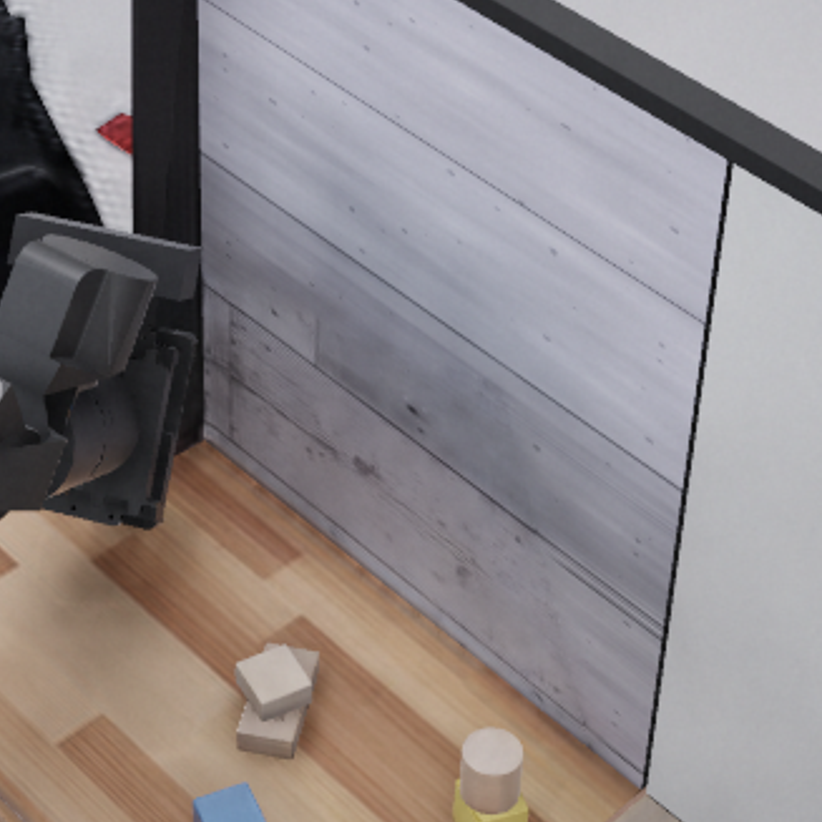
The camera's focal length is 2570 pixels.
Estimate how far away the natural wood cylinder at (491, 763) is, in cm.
116.8
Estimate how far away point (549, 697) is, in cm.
127.6
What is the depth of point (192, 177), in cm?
131.1
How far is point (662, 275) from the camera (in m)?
1.07
